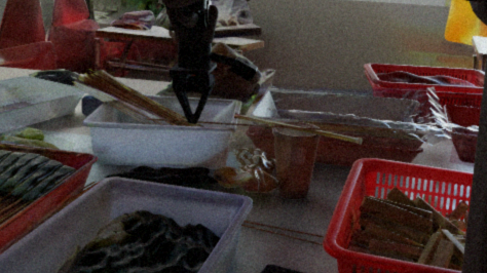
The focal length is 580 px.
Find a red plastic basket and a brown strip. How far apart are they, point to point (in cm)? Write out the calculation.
Red plastic basket: pixel (360, 176), depth ≈ 95.5 cm
Brown strip: pixel (367, 219), depth ≈ 81.9 cm
Offset in the image plane ≈ 3.4 cm
Depth offset = 95.5 - 81.9 = 13.6 cm
Straight-line distance = √(offset in the image plane² + depth offset²) = √(3.4² + 13.6²) = 14.0 cm
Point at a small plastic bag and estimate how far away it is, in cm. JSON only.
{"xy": [255, 174], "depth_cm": 103.8}
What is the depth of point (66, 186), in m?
0.982
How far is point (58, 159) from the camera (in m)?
1.097
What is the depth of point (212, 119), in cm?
138.8
